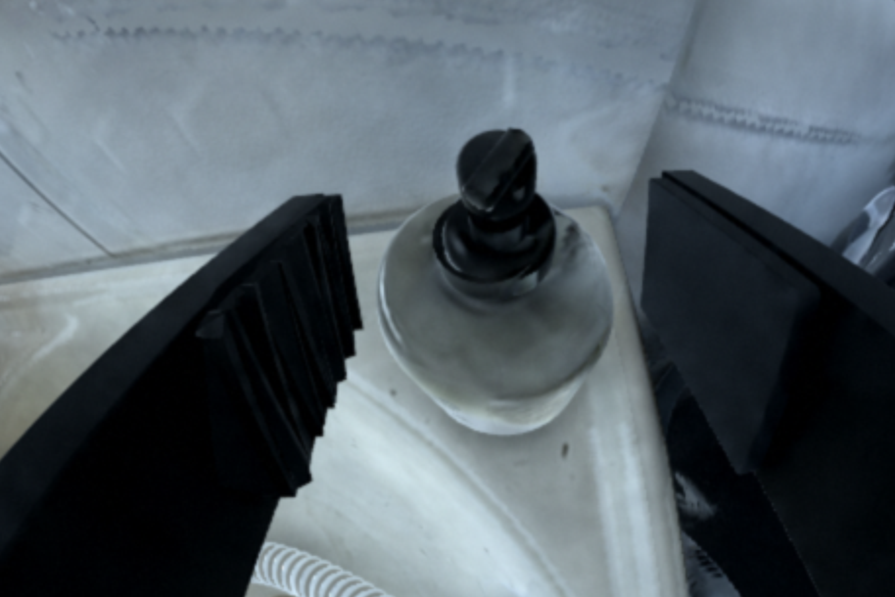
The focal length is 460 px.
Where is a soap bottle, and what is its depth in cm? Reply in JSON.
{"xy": [457, 361], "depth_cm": 11.3}
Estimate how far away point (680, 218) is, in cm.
6.6
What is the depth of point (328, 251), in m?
0.073
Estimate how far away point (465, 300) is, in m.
0.113
